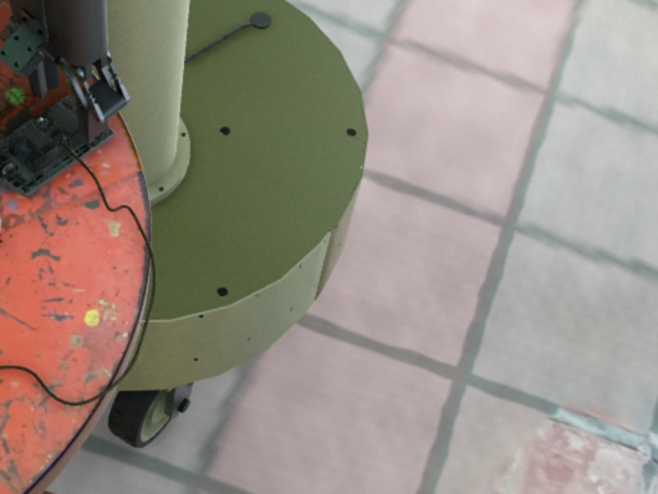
* **proximity winner the point at <224, 332> vs the point at <107, 126>:** the point at <107, 126>
* **sensor-to-point at <270, 71> distance:** 1.87 m
* **viewer distance to the point at <225, 215>:** 1.74 m
